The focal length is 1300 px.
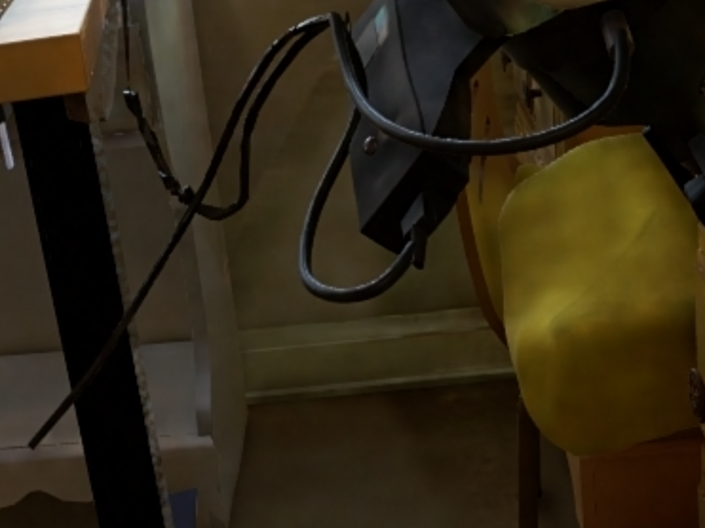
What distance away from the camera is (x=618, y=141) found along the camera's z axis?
1013 mm

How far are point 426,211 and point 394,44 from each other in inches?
3.51

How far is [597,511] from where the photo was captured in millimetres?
1497

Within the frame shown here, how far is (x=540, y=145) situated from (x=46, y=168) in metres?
0.637

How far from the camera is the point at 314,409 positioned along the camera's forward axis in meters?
1.867

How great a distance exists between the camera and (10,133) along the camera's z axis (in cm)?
139.9

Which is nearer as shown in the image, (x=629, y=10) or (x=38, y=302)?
(x=629, y=10)

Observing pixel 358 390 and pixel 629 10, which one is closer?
pixel 629 10

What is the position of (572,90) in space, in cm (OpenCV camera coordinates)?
(7.7, -6.1, 45.7)

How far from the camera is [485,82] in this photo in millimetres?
1232

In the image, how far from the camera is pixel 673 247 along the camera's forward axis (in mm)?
911

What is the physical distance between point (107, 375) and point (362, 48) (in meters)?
0.584

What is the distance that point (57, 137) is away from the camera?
3.117 feet

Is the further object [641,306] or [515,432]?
[515,432]

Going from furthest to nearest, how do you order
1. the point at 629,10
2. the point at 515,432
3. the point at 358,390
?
the point at 358,390
the point at 515,432
the point at 629,10

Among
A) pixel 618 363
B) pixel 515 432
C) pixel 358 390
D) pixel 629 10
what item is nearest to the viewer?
pixel 629 10

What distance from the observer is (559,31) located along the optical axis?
0.433m

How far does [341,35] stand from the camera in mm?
482

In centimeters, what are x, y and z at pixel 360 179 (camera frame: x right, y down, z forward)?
(0.3, -2.9, 44.6)

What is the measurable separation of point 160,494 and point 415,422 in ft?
2.472

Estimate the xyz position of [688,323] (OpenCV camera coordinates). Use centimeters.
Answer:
(21.9, 3.8, 86.3)

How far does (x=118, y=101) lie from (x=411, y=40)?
3.158 feet

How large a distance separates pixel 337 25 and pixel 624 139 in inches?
22.52
